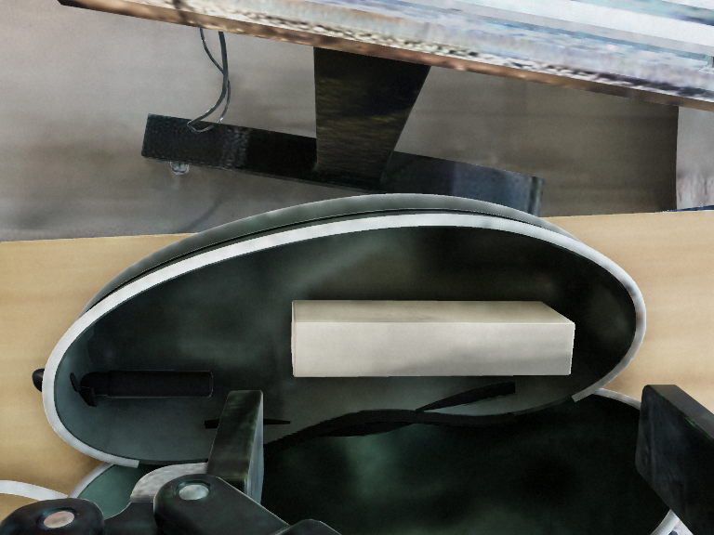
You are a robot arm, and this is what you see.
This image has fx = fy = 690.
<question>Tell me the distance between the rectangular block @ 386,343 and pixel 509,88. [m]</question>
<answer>1.084 meters</answer>
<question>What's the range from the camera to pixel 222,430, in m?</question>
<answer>0.131 meters</answer>
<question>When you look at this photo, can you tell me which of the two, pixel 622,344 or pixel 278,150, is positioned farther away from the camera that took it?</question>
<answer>pixel 278,150</answer>
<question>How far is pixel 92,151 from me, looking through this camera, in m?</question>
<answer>1.139 meters</answer>
